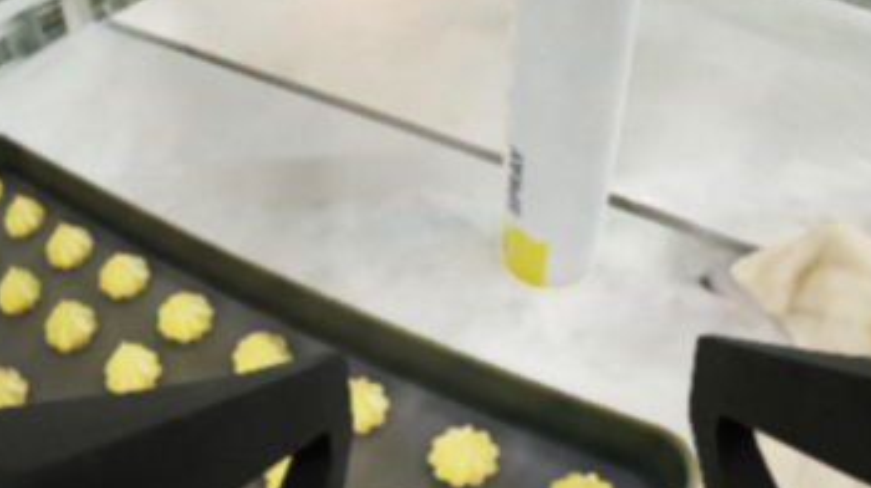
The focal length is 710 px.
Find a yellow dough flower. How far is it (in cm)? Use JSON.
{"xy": [451, 456], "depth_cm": 32.8}
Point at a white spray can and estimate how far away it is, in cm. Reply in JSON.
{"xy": [576, 118], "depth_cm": 35.8}
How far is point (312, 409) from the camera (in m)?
0.084
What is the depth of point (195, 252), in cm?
42.3
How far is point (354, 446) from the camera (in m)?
0.346
